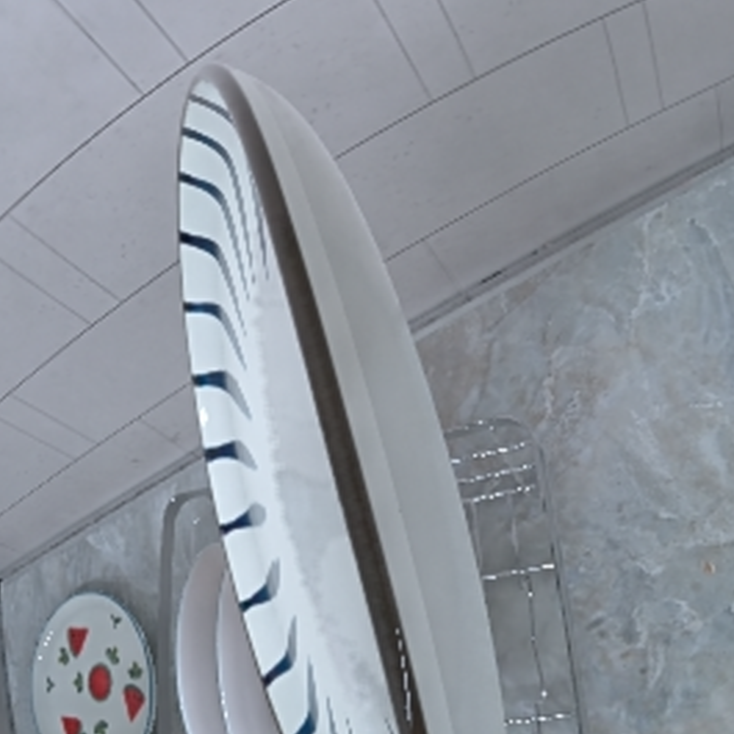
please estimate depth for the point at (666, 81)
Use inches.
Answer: 19.1 inches
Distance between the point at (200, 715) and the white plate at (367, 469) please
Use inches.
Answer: 15.1 inches
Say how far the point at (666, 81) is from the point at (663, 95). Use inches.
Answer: 0.6 inches
